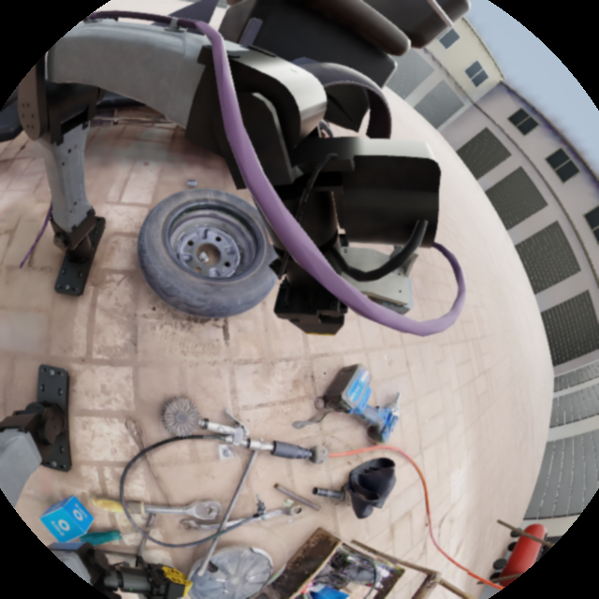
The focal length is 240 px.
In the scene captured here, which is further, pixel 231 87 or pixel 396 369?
pixel 396 369

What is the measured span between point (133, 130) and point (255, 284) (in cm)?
74.4

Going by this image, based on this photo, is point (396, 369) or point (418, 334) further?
point (396, 369)

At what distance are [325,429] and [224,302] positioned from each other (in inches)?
15.16

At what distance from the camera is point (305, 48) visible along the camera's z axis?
34.3cm

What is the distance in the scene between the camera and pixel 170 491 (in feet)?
1.049

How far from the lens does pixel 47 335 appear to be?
0.977 feet

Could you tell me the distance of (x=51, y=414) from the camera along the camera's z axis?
0.204 meters

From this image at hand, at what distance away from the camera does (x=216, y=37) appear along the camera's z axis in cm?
6.4

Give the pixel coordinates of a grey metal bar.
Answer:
[233, 500]

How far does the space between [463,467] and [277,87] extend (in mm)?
1348

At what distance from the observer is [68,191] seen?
20.3 centimetres

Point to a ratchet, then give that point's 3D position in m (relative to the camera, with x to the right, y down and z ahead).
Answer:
(206, 507), at (-0.179, 0.400, 0.324)

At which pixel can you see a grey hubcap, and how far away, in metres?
(247,571), 0.265 metres

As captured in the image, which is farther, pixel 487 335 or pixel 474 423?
pixel 487 335

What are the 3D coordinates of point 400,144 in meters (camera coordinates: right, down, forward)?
(0.061, -0.095, 0.119)

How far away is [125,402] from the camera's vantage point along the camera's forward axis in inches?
13.82

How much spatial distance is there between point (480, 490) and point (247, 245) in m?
1.643

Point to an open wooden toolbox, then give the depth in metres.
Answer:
(306,563), 0.311 metres

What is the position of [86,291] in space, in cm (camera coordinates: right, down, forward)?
(-44.8, -1.7, 37.6)

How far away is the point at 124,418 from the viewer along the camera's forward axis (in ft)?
1.105
